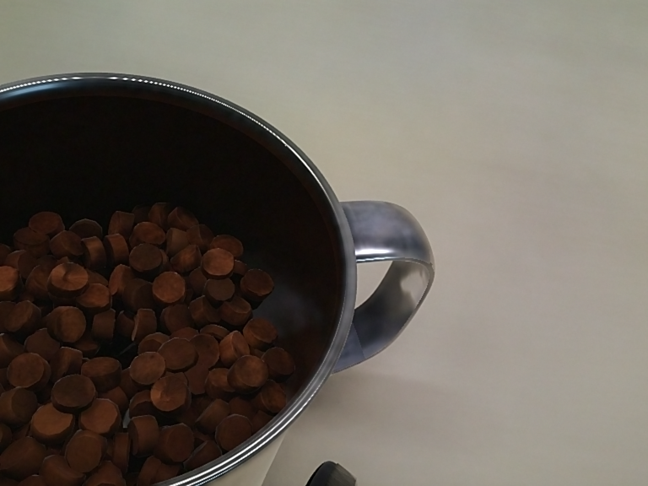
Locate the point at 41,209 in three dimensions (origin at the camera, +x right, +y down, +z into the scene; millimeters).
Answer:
(-64, -8, 150)

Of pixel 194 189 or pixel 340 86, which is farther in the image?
pixel 340 86

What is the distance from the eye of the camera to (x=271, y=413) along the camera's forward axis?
131 millimetres

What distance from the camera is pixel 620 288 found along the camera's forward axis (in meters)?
0.232

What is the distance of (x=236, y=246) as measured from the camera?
5.98 inches

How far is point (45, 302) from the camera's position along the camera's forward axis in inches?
5.48

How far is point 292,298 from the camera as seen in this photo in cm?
14.9

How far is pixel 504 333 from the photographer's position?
211 millimetres

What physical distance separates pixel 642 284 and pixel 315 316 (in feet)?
0.510

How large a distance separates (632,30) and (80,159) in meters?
0.297

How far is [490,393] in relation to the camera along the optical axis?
0.647ft

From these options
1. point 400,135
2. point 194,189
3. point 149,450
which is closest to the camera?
point 149,450

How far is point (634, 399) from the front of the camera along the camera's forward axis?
0.207m

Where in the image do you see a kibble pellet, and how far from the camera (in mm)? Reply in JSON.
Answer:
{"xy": [71, 278], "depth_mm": 136}

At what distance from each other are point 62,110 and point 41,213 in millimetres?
29

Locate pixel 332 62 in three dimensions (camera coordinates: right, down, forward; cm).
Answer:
(0.3, -7.4, 27.0)

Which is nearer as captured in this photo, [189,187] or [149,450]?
[149,450]

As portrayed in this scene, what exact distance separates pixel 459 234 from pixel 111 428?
0.144 meters
